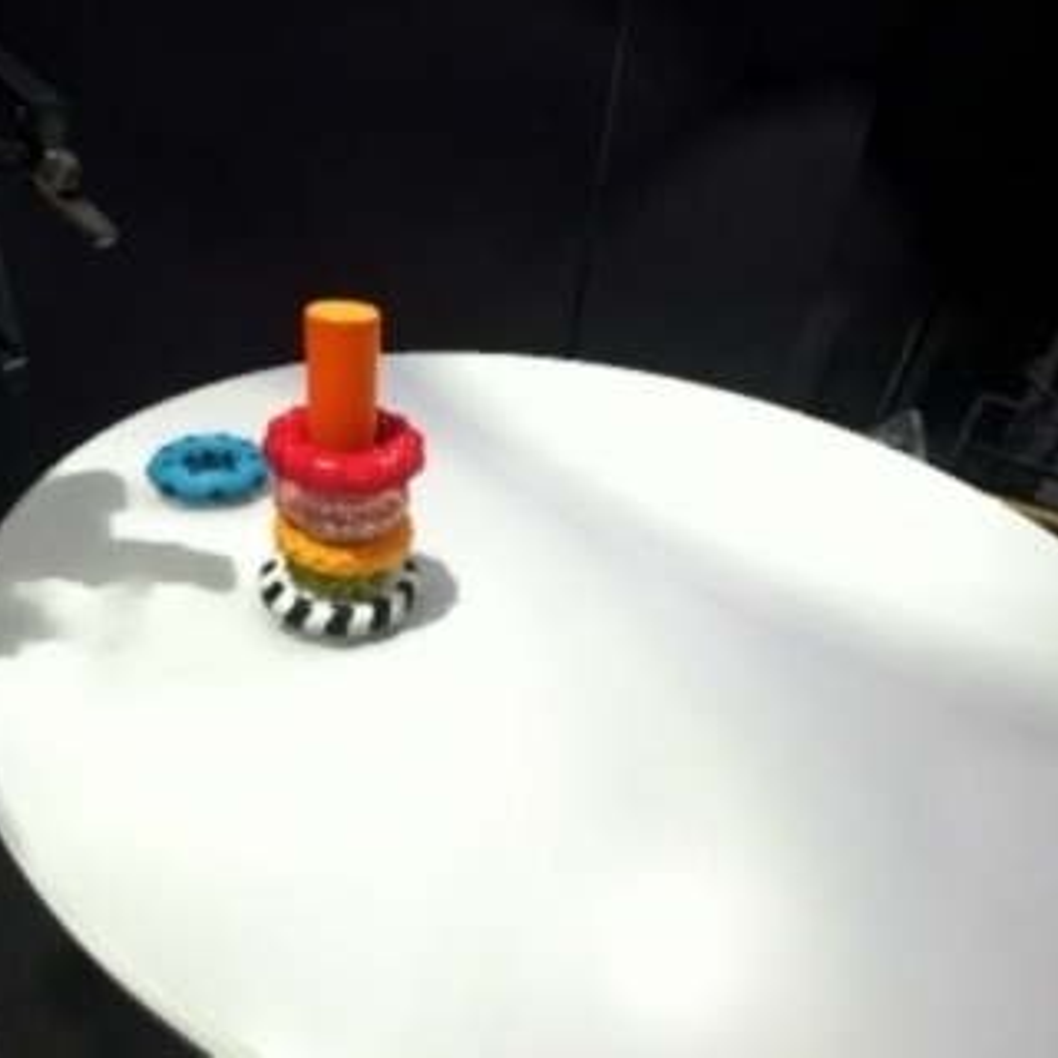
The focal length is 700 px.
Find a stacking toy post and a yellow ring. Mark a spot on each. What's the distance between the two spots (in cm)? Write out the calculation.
Stacking toy post: at (345, 385), depth ≈ 37.9 cm
Yellow ring: at (295, 543), depth ≈ 41.4 cm
Gap across the image ≈ 9.3 cm
Depth gap = 41.4 − 37.9 = 3.5 cm
Straight-line distance = √(gap across the image² + depth gap²) = √(9.3² + 3.5²) = 9.9 cm
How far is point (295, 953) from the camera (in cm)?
27.6
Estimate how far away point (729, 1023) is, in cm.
26.8
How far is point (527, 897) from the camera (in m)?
0.30
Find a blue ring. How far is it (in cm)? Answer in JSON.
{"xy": [173, 474], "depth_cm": 54.7}
